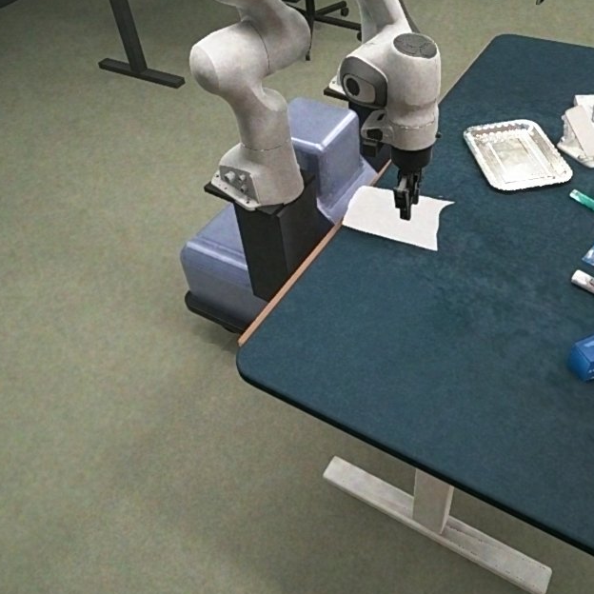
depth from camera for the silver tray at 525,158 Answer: 54.8 in.
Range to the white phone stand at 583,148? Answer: 52.5 in.
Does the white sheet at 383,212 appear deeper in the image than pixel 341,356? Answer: Yes.
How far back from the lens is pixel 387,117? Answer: 40.7 in.
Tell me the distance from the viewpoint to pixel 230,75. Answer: 43.2 in.
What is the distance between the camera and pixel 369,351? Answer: 42.1 in.
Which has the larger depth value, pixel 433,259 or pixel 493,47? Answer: Pixel 493,47.
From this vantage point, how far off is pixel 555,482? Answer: 34.7 in.
